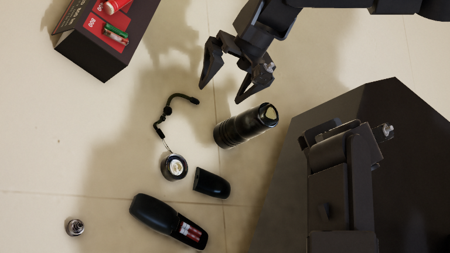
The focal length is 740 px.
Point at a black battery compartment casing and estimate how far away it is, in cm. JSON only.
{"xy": [147, 215], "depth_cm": 126.4}
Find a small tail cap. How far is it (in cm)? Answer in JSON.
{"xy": [77, 229], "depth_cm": 118.9}
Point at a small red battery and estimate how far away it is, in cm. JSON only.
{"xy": [123, 40], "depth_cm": 124.1}
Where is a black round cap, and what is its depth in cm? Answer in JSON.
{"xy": [169, 167], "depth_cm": 132.0}
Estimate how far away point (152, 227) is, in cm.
127.2
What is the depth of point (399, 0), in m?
1.20
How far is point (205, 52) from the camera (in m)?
1.27
